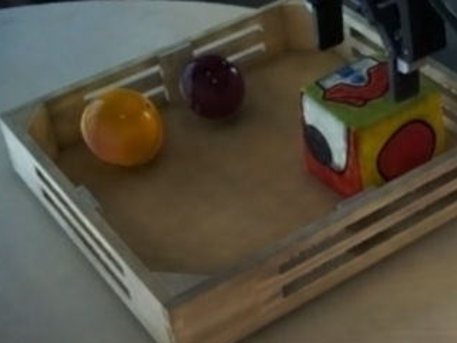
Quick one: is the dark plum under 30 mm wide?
no
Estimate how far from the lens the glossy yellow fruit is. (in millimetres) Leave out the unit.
808
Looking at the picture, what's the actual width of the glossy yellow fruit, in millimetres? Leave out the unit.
61
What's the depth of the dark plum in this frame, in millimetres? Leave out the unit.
857
